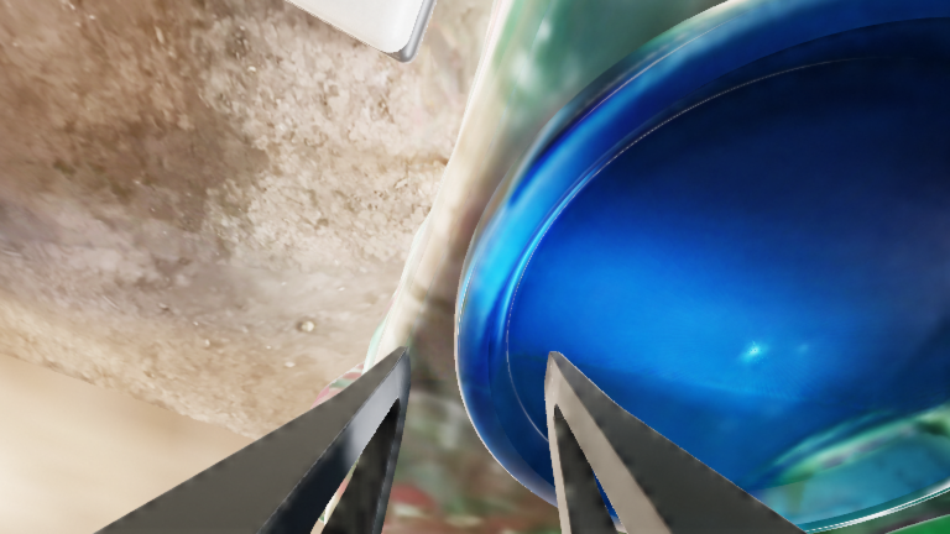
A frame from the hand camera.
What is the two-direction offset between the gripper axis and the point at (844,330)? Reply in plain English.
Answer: 111 millimetres right and 9 millimetres up.
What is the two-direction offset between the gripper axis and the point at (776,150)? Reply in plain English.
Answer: 71 millimetres right and 62 millimetres up.
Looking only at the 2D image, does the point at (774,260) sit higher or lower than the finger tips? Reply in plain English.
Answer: In the 2D image, the point at (774,260) appears higher than the finger tips.
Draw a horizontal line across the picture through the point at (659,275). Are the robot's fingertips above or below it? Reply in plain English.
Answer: The robot's fingertips appear below the point at (659,275) in the picture.
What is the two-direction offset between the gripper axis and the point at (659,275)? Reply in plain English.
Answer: 52 millimetres right and 27 millimetres up.
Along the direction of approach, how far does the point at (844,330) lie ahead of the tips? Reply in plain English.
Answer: Still 8 millimetres.
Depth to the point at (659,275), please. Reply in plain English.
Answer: 105 millimetres, roughly.
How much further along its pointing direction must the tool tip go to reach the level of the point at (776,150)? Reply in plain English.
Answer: 9 millimetres from the fingertips.
